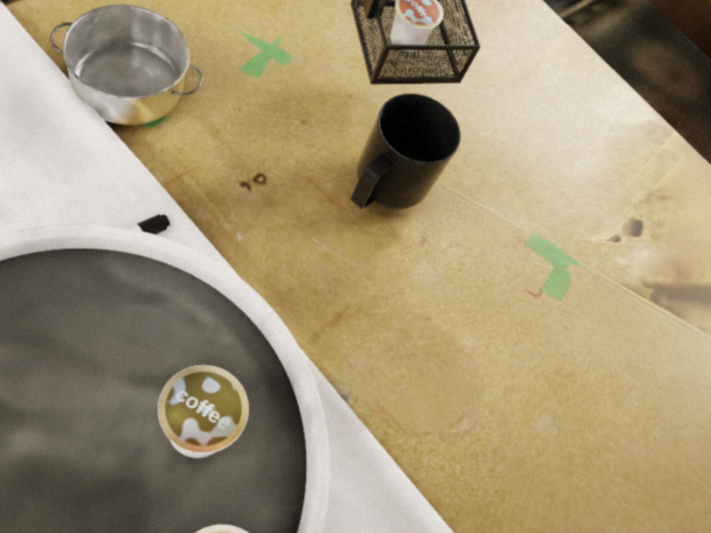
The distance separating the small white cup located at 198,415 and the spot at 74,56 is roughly 493 millimeters.
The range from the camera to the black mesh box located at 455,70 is 796 millimeters.
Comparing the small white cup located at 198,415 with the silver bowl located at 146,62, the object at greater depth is the silver bowl.
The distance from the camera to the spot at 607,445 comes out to 726 millimeters.
